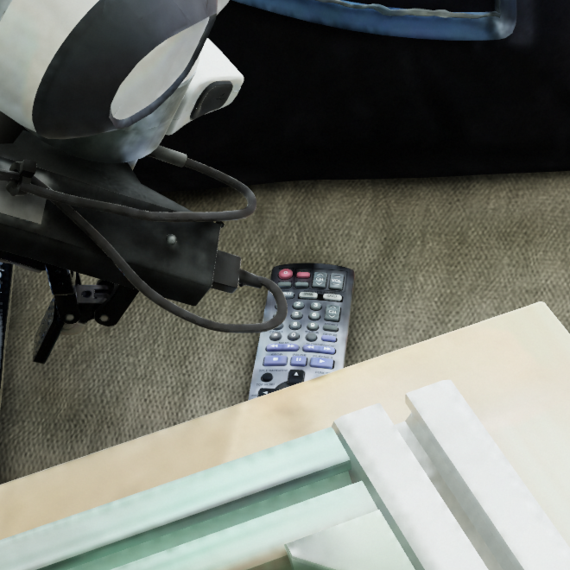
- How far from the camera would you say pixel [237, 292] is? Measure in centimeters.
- I'd say 95.6 centimeters.
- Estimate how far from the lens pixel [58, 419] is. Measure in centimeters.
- Pixel [58, 419] sits about 89.3 centimeters away.
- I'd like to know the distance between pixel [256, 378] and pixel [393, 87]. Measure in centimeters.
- They're about 20.5 centimeters apart.
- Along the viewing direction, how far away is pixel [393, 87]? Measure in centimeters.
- That's 95.9 centimeters.
